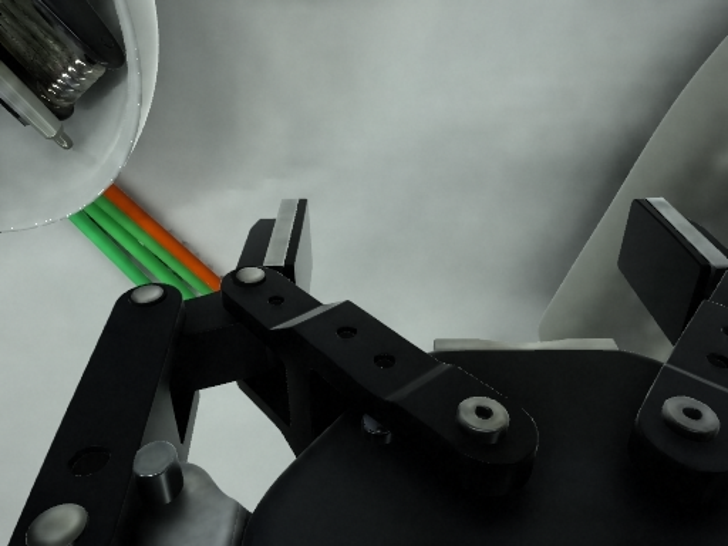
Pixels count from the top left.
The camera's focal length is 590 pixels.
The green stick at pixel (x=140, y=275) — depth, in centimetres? 33.4 centimetres
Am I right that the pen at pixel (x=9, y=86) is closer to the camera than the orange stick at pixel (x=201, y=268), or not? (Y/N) Y
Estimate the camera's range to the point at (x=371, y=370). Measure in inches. 3.3 inches
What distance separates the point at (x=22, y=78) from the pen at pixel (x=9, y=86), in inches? 0.6 inches
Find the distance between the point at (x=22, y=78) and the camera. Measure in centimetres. 22.2 centimetres
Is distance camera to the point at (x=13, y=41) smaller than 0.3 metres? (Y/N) Y
